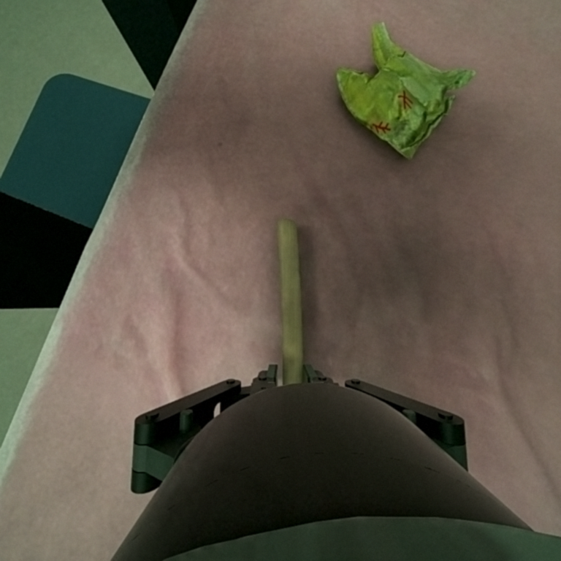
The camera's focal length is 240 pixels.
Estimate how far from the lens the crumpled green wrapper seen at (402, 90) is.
Estimated at 19.6cm.
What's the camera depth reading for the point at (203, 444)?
Roughly 4.4cm from the viewpoint.
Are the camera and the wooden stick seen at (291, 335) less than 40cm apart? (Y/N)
Y
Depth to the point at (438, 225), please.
Close to 21.7cm.
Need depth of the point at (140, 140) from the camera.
It's 22.2cm away.
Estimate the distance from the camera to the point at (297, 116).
22.6cm from the camera.
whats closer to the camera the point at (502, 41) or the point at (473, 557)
The point at (473, 557), it seems.
